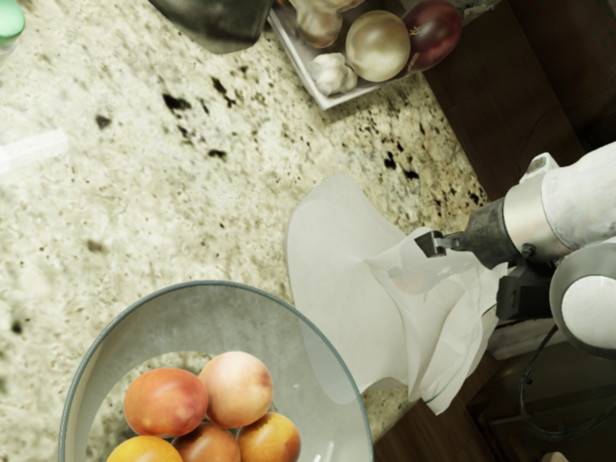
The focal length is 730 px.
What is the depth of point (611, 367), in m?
2.030
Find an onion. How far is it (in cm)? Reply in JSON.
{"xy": [375, 46], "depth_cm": 90.3}
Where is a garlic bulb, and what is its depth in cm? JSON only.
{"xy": [343, 77], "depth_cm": 89.6}
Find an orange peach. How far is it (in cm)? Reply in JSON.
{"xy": [163, 397], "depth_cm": 58.1}
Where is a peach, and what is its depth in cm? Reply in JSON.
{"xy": [237, 393], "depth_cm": 62.2}
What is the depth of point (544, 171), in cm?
75.3
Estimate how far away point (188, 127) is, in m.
0.779
